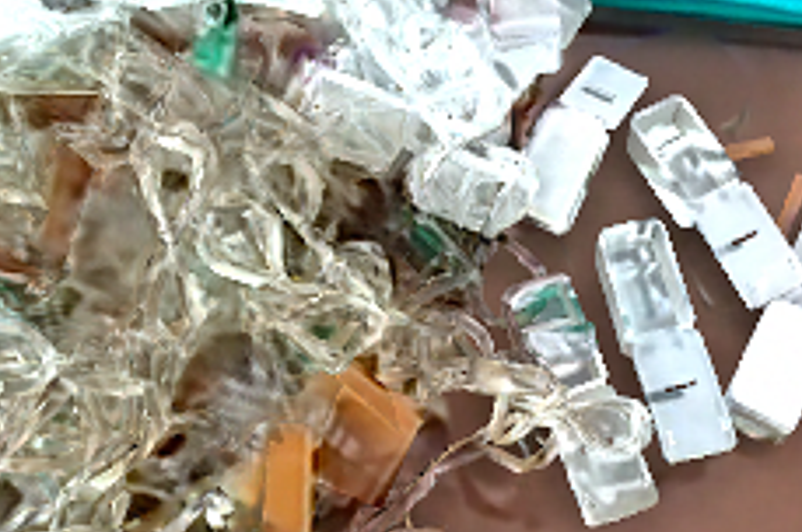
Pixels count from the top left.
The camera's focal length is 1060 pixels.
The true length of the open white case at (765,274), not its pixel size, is 0.054 m.
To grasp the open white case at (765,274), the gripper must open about 0.017 m.
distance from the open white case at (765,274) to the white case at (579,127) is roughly 0.052 m
